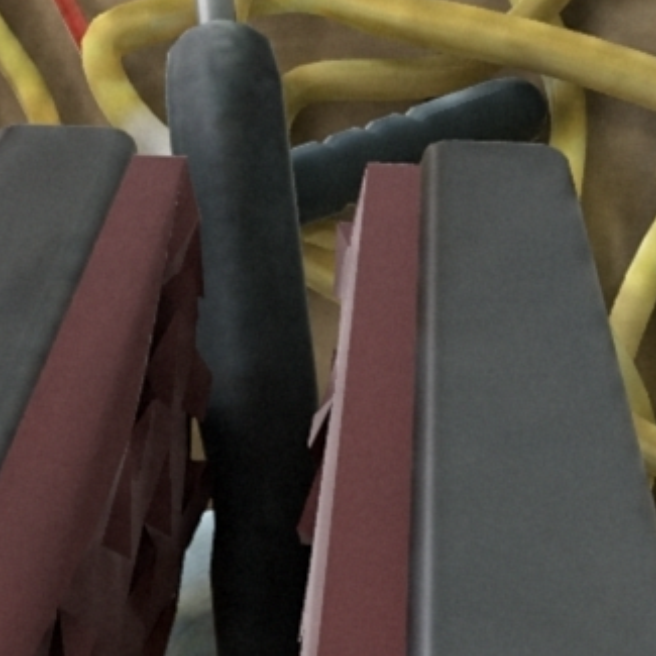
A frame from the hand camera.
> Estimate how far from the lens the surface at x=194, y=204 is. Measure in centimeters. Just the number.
6.7
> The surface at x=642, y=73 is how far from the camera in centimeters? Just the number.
12.0
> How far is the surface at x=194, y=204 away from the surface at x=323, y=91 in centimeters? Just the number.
6.2
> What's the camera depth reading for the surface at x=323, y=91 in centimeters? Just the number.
12.8
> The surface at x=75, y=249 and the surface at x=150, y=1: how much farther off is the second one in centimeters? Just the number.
6.7
